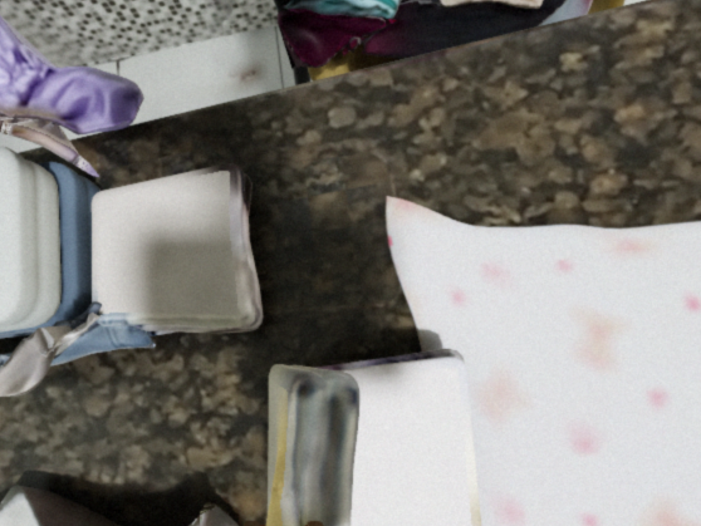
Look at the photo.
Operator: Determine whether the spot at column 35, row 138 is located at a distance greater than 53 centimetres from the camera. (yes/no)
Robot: no
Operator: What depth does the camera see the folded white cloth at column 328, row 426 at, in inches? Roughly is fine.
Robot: 6 inches
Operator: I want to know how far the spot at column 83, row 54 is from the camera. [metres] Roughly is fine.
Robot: 1.16 metres
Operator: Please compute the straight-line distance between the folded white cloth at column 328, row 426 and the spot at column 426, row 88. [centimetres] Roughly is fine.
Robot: 27 centimetres
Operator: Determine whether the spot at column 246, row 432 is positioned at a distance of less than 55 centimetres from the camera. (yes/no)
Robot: yes
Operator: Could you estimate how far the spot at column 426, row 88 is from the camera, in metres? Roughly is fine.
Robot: 0.34 metres
